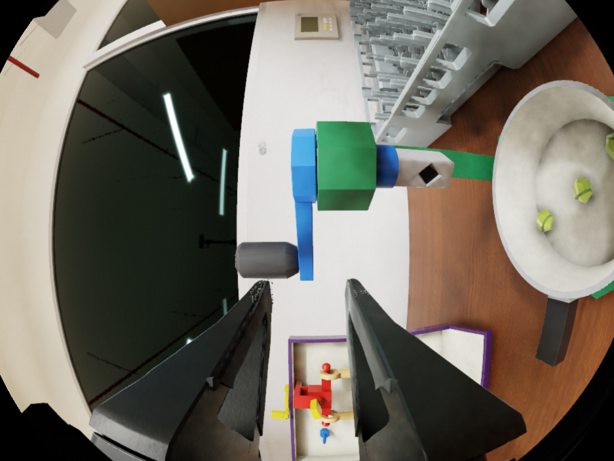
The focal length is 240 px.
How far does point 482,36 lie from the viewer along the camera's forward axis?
0.114m

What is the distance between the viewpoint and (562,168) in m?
0.105

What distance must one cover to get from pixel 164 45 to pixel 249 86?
20.35 inches

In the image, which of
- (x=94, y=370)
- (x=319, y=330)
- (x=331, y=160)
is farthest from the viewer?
(x=94, y=370)

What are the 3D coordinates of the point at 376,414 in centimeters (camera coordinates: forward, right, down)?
(6.3, 2.4, 6.5)

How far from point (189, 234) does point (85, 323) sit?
0.633 meters

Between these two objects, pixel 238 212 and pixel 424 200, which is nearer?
pixel 424 200

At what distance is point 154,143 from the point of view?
57.8cm

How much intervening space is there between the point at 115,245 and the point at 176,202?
0.902 feet

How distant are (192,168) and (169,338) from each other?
48.3 cm

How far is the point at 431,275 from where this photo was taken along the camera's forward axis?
38.8 centimetres

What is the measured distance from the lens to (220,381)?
4.3 centimetres

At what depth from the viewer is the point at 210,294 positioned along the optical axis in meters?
0.561

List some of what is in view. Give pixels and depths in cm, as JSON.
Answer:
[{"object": "crank", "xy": [251, 261], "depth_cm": 11.6}, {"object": "green chunk", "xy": [578, 191], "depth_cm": 8.5}, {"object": "red mechanism", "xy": [318, 389], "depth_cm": 26.1}]

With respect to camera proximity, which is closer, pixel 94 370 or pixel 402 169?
pixel 402 169

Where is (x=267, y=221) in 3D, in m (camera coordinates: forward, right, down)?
(0.509, -0.085, -0.020)

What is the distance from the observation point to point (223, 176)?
56.8 centimetres

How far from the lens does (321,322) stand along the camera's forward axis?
1.641 feet
